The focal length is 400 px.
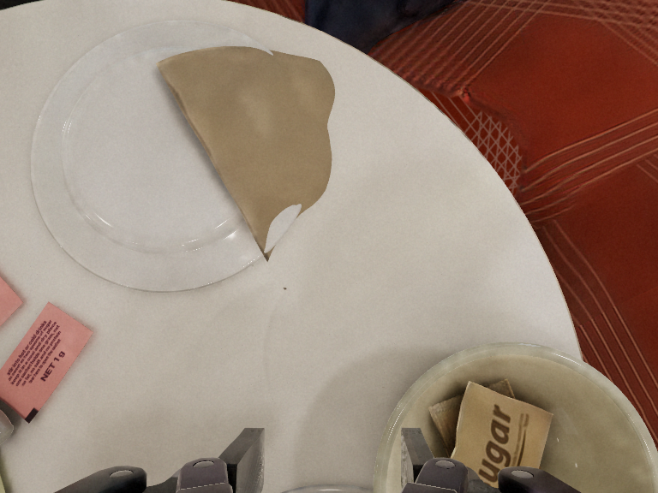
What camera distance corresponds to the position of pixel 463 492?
0.093 m

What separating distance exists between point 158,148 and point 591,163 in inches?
20.98

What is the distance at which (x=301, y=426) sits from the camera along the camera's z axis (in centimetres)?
24.5

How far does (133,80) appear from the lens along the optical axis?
27.3 cm

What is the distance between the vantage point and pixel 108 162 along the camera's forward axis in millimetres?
266

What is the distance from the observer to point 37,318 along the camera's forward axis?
10.39 inches

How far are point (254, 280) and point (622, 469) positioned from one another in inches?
8.76

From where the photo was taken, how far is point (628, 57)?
0.530m

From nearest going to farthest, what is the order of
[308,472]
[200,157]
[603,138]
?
1. [308,472]
2. [200,157]
3. [603,138]

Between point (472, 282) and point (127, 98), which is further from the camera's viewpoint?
point (127, 98)

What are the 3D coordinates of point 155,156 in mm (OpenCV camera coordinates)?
(-110, -58, 264)

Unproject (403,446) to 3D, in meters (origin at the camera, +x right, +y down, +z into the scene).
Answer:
(0.026, 0.068, 0.135)

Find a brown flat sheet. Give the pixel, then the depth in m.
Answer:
(280, 155), 0.260 m

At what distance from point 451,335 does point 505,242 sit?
0.070 metres

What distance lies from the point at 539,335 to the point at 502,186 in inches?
3.85

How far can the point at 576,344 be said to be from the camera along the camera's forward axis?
23.9 cm

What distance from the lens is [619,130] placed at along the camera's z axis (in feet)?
1.705

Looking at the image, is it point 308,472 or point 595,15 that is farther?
point 595,15
